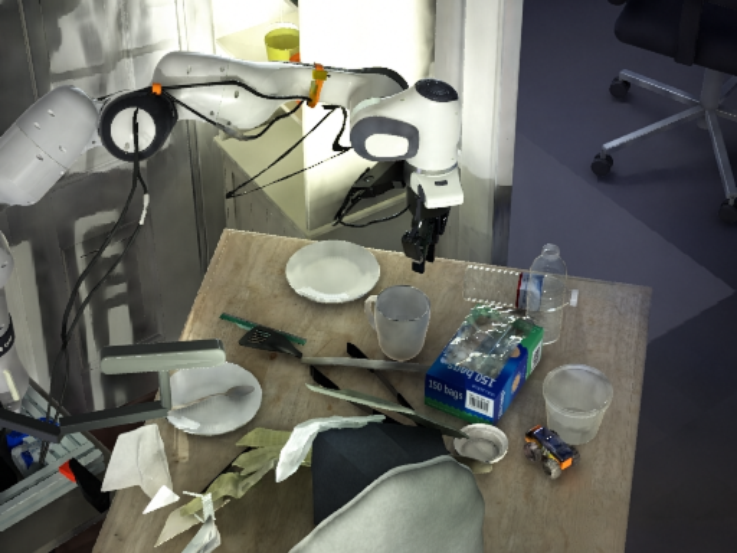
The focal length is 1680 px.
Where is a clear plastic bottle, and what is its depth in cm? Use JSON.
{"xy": [543, 291], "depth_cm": 283.5}
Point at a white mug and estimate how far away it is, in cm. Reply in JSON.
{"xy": [406, 340], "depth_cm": 283.5}
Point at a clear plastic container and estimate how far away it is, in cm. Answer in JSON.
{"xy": [572, 392], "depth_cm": 272.4}
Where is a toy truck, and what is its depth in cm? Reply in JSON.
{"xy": [553, 442], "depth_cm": 268.6}
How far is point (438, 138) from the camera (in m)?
2.666
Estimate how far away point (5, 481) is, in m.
2.744
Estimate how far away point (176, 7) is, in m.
3.464
